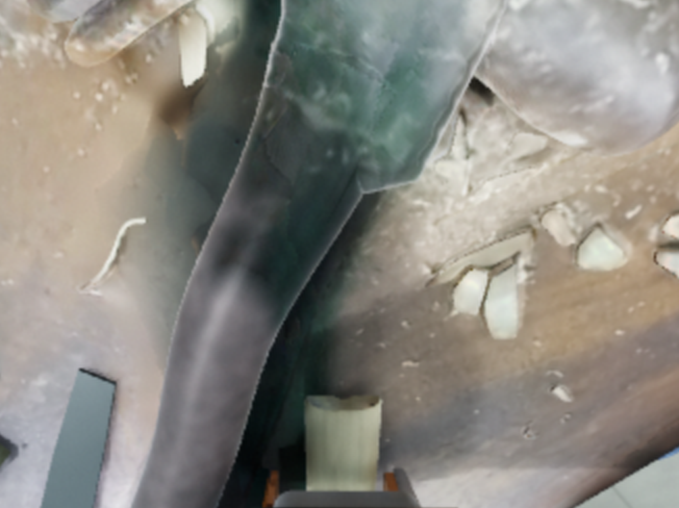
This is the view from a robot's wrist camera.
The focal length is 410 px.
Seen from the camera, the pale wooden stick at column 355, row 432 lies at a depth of 0.128 metres.
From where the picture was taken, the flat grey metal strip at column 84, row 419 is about 0.129 metres away.
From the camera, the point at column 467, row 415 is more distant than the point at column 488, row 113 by 0.022 metres.
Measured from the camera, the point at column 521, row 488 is 0.147 metres away.
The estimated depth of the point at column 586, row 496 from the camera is 0.150 metres.
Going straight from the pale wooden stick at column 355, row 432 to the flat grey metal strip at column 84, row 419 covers 0.092 metres.
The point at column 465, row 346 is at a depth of 0.133 metres.
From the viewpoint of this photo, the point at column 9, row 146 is 0.112 metres away.
